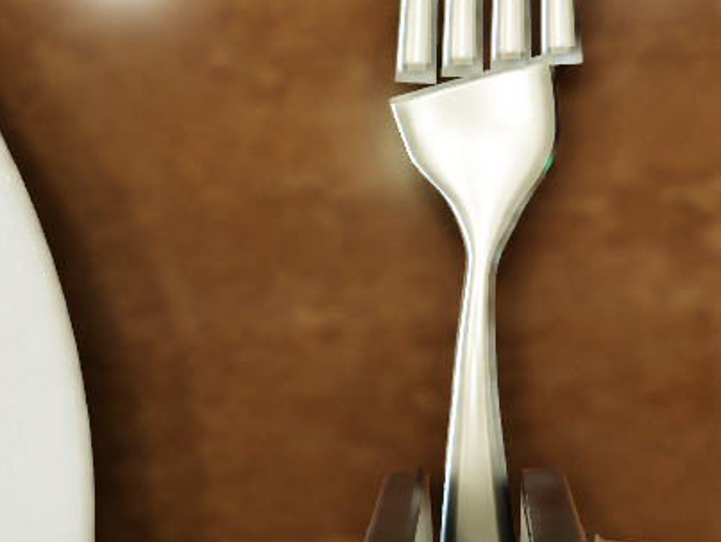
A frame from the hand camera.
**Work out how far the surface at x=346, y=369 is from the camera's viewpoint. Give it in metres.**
0.184 metres

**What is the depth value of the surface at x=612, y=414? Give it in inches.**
7.1 inches

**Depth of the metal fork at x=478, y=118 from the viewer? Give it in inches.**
6.5 inches

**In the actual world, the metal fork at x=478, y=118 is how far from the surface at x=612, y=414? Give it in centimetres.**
5.1 centimetres

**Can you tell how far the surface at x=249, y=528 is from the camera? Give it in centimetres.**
18.9 centimetres

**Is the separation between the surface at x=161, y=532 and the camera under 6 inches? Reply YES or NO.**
NO

